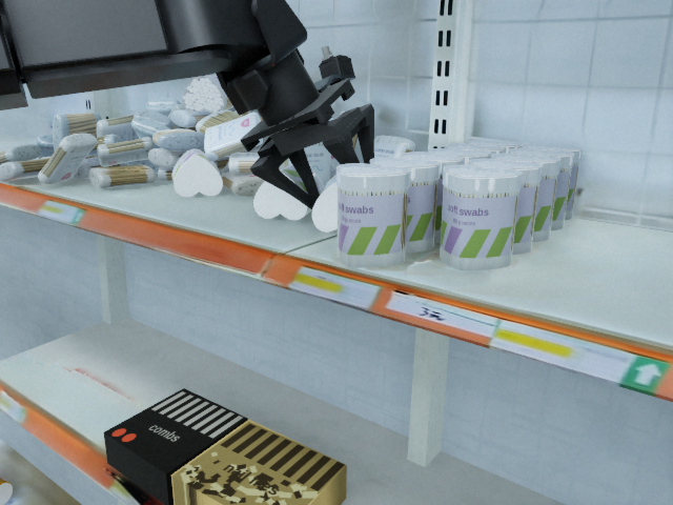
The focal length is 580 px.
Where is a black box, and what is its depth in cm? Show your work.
Location: (167, 424)
Opposite edges: (129, 478), (201, 396)
Apparent size = sqrt((201 - 129)^2 + (478 - 396)^2) = 109 px
Real size: about 14.8 cm
Distance from the camera = focal length * real size / apparent size = 580 * 14.8 / 109 = 78.8 cm
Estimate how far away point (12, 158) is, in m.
0.85
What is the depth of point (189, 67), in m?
0.45
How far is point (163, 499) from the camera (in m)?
0.72
